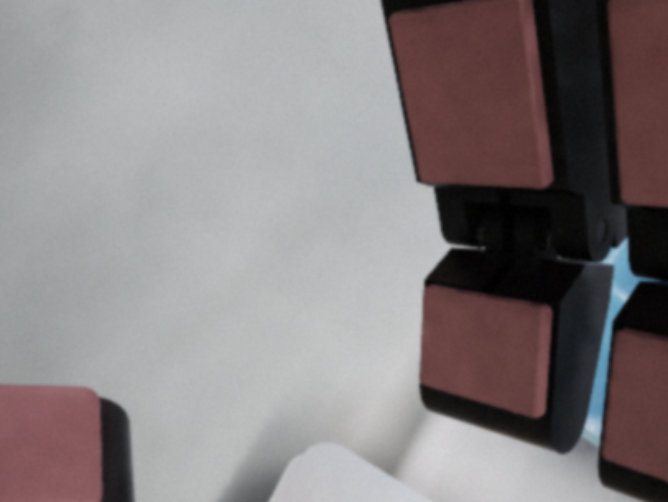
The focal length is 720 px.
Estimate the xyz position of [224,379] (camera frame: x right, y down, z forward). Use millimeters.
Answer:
(-33, 39, 215)

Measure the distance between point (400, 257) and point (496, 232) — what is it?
0.120 meters

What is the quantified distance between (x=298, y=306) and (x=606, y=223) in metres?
0.123

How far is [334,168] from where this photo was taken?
25.8cm

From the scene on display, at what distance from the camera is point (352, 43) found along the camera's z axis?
28.6 cm

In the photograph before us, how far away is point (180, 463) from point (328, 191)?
105 mm

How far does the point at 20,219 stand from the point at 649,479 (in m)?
0.184

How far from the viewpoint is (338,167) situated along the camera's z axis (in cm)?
25.9

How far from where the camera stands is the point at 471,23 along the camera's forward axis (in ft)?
0.352

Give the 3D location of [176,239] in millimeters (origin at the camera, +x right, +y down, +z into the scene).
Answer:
(-51, -4, 229)

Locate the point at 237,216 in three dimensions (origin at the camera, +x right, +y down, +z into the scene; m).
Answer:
(-0.033, -0.012, 0.239)

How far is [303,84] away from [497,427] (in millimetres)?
174

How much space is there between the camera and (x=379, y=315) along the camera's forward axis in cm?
23.9

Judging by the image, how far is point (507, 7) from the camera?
0.103 meters

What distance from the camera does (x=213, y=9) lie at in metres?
0.274

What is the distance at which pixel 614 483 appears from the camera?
0.117 meters

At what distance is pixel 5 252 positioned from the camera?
21.1 centimetres
